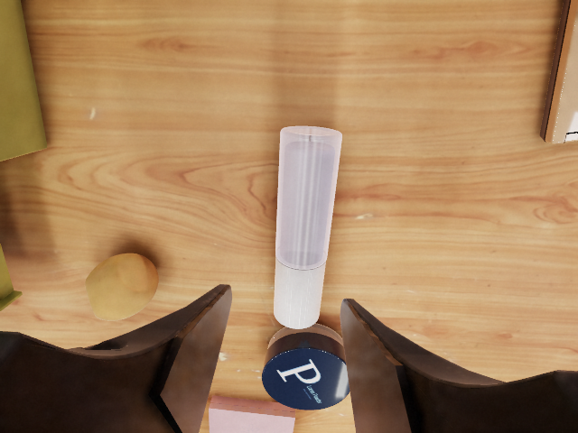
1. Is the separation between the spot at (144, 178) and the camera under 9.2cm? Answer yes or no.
no
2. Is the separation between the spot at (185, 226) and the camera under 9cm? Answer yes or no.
no
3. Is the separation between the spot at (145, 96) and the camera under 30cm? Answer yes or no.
yes
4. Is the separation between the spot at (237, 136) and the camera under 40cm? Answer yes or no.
yes
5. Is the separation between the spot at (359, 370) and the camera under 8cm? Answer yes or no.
no
